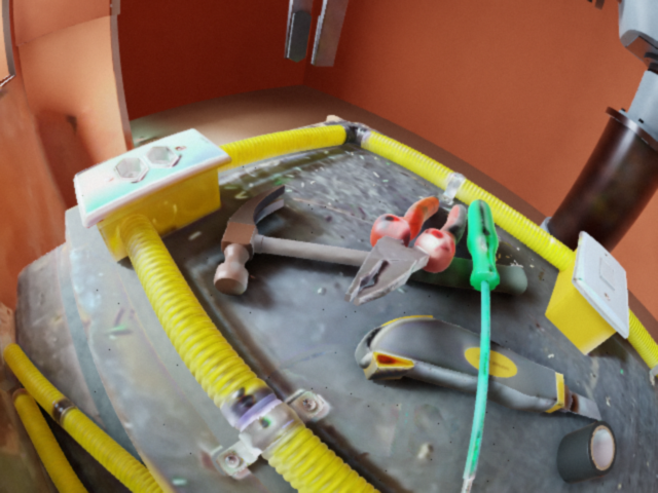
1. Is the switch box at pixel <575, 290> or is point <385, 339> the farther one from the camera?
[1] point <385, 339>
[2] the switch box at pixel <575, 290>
[2]
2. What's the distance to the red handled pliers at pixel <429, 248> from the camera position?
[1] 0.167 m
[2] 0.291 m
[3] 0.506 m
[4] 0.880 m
[1]
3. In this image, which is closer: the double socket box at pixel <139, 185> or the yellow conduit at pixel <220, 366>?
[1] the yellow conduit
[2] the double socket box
[1]
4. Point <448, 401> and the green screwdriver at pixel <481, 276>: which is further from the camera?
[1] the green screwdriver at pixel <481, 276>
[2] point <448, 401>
[1]
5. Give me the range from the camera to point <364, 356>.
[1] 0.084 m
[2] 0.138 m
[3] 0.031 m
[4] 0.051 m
[2]
